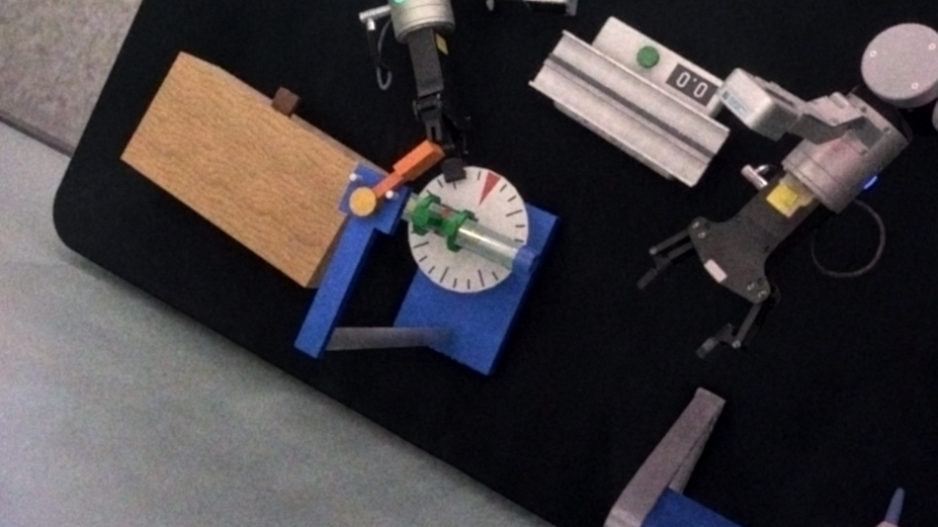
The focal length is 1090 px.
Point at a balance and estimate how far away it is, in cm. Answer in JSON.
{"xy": [638, 98], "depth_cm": 99.6}
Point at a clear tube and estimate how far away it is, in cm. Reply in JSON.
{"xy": [503, 256], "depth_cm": 88.9}
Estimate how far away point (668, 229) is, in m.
1.007
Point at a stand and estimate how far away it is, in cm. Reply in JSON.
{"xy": [465, 318], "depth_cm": 103.8}
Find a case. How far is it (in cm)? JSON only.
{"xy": [200, 114], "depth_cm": 110.8}
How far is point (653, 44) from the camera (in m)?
1.009
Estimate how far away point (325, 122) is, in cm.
114.5
